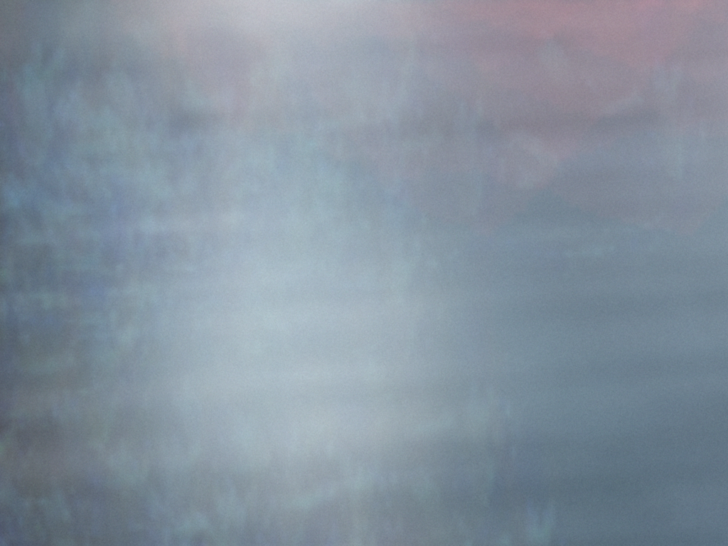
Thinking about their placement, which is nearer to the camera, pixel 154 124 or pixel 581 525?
pixel 581 525

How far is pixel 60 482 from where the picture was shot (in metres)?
0.138

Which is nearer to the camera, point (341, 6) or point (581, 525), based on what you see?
point (581, 525)

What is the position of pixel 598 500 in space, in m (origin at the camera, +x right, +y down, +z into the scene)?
(0.038, 0.037, 0.136)

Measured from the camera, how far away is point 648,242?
0.485 feet

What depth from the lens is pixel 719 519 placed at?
0.443ft

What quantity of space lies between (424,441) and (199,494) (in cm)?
3.8

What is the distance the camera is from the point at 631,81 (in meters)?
0.157

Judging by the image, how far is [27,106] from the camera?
15.7cm

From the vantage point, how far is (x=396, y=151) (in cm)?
15.3

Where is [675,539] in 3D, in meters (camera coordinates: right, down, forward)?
(0.050, 0.042, 0.134)

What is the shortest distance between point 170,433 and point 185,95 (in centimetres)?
6.2

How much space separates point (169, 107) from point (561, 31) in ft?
0.246

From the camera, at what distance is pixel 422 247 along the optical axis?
0.487 ft

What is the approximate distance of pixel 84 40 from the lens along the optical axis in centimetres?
16.1

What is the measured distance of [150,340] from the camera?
0.144 metres

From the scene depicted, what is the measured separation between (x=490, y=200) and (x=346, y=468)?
0.053 metres

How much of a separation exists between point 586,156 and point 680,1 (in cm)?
3.8

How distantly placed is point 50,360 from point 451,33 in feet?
0.307

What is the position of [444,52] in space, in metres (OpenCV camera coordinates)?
(0.015, -0.042, 0.159)
